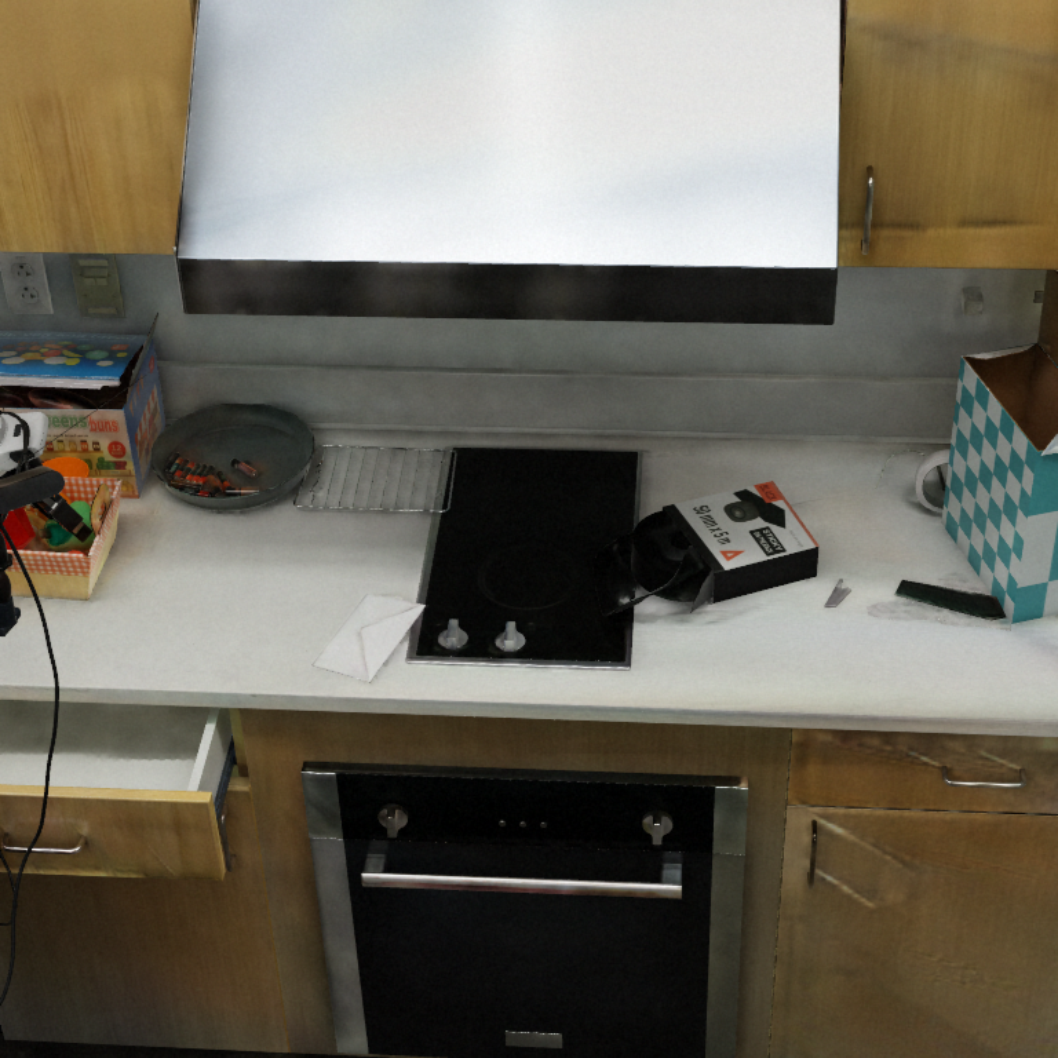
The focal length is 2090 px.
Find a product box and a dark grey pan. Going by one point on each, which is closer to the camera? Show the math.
Product box: pixel (728, 537), depth ≈ 290.2 cm
Dark grey pan: pixel (227, 431), depth ≈ 323.0 cm
Compare the depths: 290.2 < 323.0
Closer to the camera: product box
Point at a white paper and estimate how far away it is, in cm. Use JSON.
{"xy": [380, 619], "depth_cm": 286.5}
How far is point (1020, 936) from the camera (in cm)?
295.8
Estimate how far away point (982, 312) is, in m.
3.001
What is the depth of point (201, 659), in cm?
281.7
